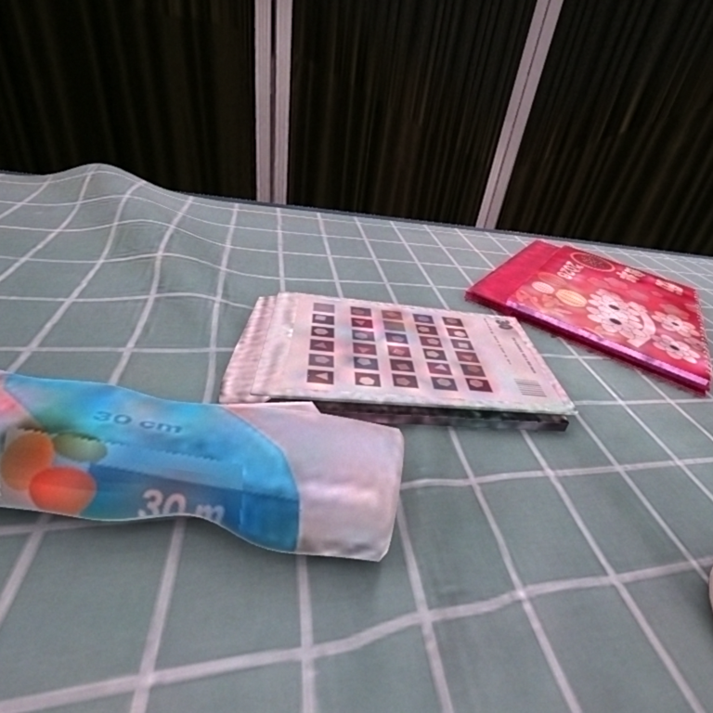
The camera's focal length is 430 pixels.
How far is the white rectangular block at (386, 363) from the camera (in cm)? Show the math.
Physical size ~ 16.9 cm
Opposite edges: (235, 346), (558, 383)
Apparent size = sqrt((558 - 235)**2 + (383 - 346)**2) = 325 px
Distance from the camera = focal length * physical size / apparent size = 430 * 16.9 / 325 = 22.4 cm
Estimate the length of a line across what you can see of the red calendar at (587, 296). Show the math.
Physical size ~ 17.9 cm
Opposite edges: (505, 262), (708, 346)
Apparent size = sqrt((708 - 505)**2 + (346 - 262)**2) = 220 px
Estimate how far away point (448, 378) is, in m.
0.218
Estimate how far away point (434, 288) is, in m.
0.342
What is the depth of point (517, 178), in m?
1.066
